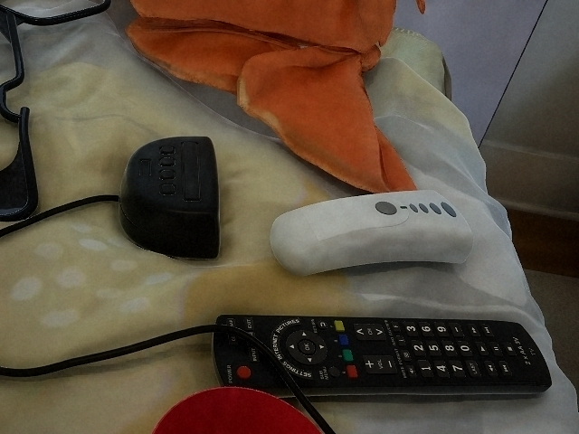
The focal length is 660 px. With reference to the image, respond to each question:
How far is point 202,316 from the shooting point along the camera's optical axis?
0.389m

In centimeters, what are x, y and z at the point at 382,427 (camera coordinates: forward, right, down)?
(37.6, 5.2, 11.9)

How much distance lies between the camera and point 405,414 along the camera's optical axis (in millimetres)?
392

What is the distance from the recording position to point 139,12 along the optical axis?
1.897ft

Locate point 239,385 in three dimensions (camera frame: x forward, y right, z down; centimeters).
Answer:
(35.0, -2.6, 8.9)

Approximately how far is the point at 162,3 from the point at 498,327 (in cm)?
38.2

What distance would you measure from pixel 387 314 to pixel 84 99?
0.978 ft

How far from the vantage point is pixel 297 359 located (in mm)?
369

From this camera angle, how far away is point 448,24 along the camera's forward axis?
4.463 ft

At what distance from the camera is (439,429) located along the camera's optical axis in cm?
38.8

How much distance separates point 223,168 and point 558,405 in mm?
289

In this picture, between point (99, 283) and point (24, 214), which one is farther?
point (24, 214)

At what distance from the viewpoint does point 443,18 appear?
1.352m

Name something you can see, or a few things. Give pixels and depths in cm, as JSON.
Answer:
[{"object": "white remote control", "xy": [316, 241], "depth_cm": 41.9}, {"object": "black remote control", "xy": [422, 344], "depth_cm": 40.0}, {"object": "black cord", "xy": [192, 332], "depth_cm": 35.7}]

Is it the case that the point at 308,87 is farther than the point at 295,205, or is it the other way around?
the point at 308,87

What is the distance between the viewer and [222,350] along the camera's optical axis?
36.4 cm

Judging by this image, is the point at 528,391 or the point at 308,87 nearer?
the point at 528,391

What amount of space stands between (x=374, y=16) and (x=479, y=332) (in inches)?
13.83
